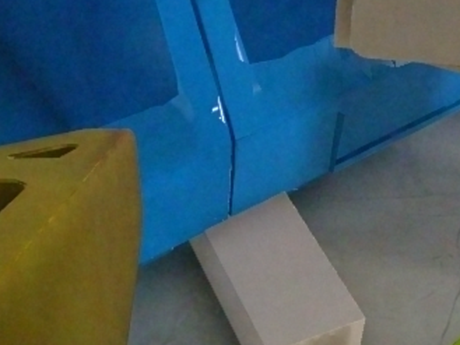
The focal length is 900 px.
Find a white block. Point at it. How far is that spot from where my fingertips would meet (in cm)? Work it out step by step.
Where the fingertips would meet: at (321, 176), depth ≈ 10.0 cm
White block: at (292, 335), depth ≈ 25.7 cm
Forward = object depth − fingertip depth = 25.7 − 10.0 = 15.7 cm
Right of the fingertips ≈ -0.1 cm
Down from the fingertips ≈ 6.0 cm
Straight-line distance = √(forward² + right² + down²) = √(15.7² + (-0.1)² + 6.0²) = 16.8 cm
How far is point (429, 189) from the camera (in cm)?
34.1
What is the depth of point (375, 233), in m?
0.322
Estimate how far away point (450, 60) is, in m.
0.137
